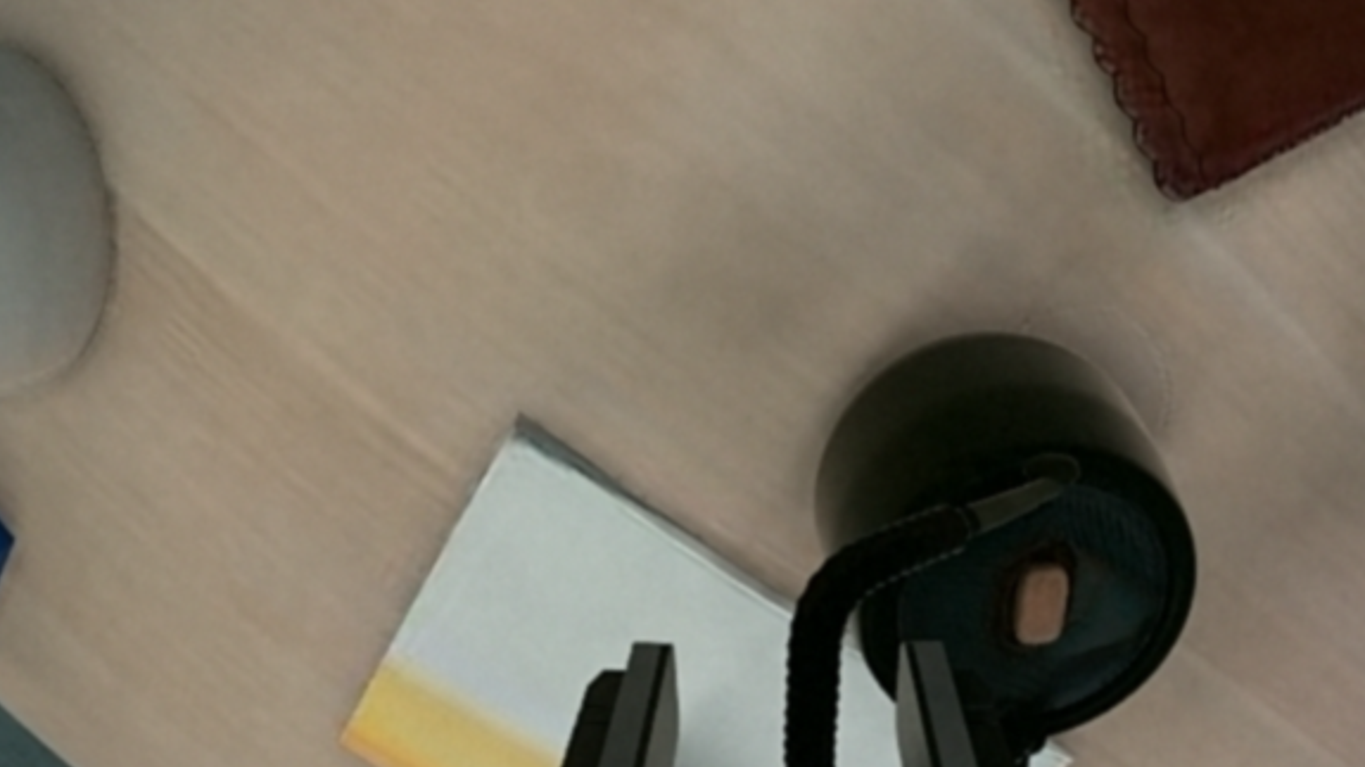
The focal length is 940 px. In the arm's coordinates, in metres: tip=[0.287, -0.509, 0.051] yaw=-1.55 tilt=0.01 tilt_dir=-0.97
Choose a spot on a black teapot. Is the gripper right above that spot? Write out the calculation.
Black teapot: at (881, 476)
Spot straight below the gripper: (783, 459)
Error right in the image ≈ 0.020 m
Error up in the image ≈ 0.020 m
Image right, in the arm's axes = (cos(yaw), sin(yaw)) = (cos(-1.55), sin(-1.55)) = (0.021, -1.000)
Image up, in the arm's axes = (-sin(yaw), cos(yaw)) = (1.000, 0.021)
Move = error right × image right + error up × image up = 0.020 × (0.021, -1.000) + 0.020 × (1.000, 0.021) = (0.020, -0.020) m
New position = tip + move = (0.287, -0.509) + (0.020, -0.020) = (0.307, -0.529) m
Distance to move = √(0.020² + (-0.020)²) = 0.028 m
Lined up (within 0.02 m)? 0.028 ≥ 0.02, so no
